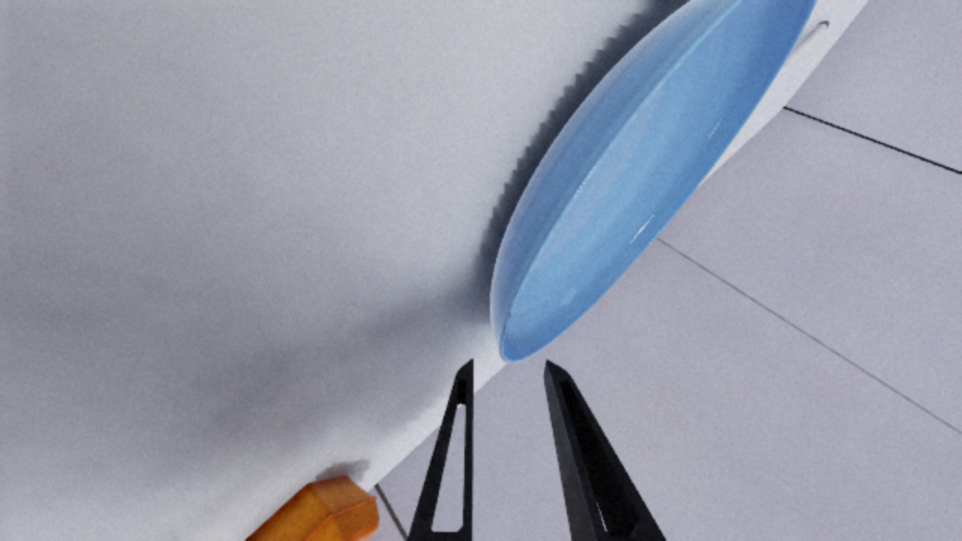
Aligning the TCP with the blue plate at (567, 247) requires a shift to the right.
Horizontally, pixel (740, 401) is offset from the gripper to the right.
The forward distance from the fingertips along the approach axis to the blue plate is 89 mm.
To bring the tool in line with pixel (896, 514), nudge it right.
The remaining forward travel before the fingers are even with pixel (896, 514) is 23 mm.
